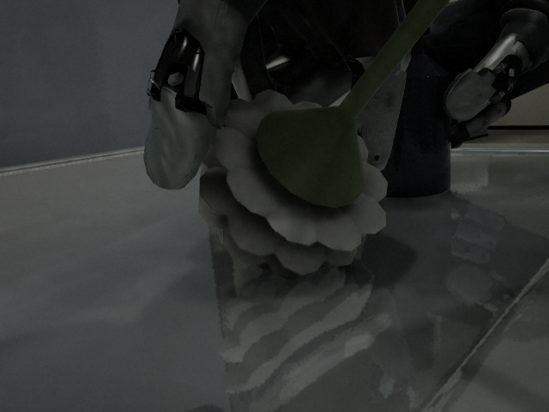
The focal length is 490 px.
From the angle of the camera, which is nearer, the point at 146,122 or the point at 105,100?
the point at 105,100

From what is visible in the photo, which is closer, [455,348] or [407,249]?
[455,348]

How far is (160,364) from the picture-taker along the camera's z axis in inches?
3.92

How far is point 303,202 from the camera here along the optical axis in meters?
0.130

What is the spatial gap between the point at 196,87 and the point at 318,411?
0.233ft

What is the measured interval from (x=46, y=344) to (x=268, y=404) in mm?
58

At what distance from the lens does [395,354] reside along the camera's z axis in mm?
96

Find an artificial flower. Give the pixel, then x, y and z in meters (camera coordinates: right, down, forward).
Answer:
(285, 158), at (0.003, -0.012, 0.123)

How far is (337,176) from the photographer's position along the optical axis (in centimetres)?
12.4

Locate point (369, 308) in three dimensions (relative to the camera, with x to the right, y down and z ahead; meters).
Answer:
(0.022, 0.024, 0.117)

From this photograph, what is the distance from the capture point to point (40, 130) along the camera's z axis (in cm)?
75.5

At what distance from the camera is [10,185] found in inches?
14.93

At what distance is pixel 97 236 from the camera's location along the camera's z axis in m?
0.204

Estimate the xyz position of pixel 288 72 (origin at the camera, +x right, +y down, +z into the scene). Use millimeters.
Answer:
(5, -49, 182)

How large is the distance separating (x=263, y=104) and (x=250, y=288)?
53 mm

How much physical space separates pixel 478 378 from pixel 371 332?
0.089 feet

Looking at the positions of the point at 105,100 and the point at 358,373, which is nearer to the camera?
the point at 358,373

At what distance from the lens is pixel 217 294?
133mm
